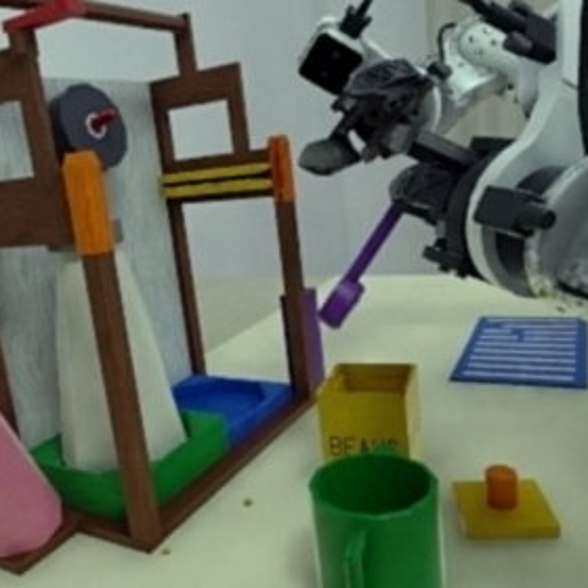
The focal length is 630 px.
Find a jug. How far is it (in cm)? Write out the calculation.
Pixel: (389, 542)
Edges: (315, 544), (442, 529)
Span in pixels = √((442 - 315)² + (544 - 529)²) = 128 px
Physical span ≈ 5.7 cm
Depth = focal length · physical span / span in pixels = 630 · 5.7 / 128 = 28.1 cm
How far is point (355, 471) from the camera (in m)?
0.320
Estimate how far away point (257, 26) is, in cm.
159.1
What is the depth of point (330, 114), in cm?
198.8
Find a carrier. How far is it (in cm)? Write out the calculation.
Pixel: (3, 127)
Edges: (106, 541), (127, 6)
Span in pixels = √((127 - 106)² + (541 - 6)²) = 535 px
Physical span ≈ 35.2 cm
Depth = focal length · physical span / span in pixels = 630 · 35.2 / 535 = 41.5 cm
